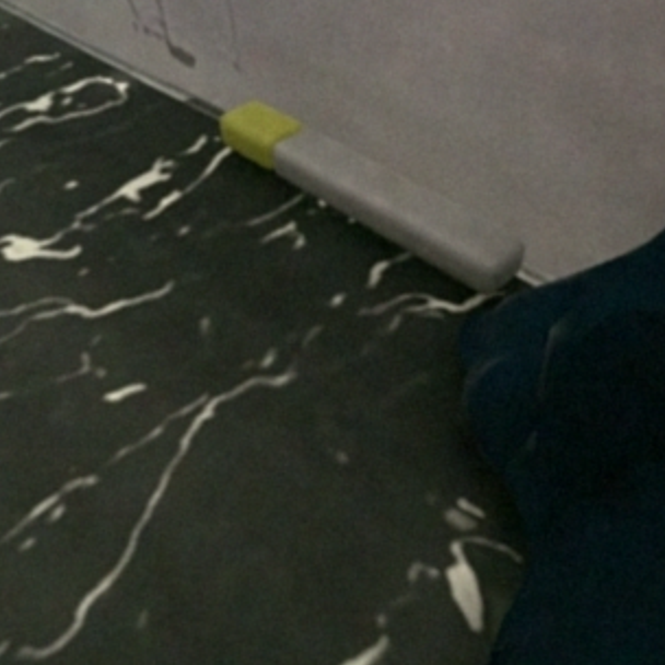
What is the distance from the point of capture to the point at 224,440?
0.15 m

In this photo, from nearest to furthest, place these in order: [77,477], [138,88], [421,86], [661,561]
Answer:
1. [661,561]
2. [77,477]
3. [421,86]
4. [138,88]

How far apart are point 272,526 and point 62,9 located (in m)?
0.30

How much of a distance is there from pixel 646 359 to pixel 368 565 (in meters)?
0.06

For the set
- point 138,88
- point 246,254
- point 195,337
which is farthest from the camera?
point 138,88

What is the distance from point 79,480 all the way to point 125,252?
0.07 m

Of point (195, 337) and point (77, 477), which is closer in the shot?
point (77, 477)

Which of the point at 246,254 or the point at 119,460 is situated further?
the point at 246,254

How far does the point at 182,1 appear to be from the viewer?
0.28 m

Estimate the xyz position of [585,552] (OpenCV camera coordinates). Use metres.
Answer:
(0.039, 0.034, 0.112)

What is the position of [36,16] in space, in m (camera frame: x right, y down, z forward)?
(-0.144, -0.154, 0.365)

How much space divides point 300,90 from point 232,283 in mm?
101

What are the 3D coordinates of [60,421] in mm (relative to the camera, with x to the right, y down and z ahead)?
(-57, 19, 158)

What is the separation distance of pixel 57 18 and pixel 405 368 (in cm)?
28.5

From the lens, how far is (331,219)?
20.4 centimetres

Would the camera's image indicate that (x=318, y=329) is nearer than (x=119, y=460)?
No

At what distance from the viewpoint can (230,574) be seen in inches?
5.21

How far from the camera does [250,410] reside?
0.16m

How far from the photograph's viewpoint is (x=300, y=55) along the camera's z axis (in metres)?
0.25

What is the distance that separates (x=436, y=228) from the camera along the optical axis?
0.18 m

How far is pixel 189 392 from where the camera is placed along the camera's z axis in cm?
16.2

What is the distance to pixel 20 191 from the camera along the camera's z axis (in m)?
0.22

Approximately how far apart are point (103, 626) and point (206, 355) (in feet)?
0.20
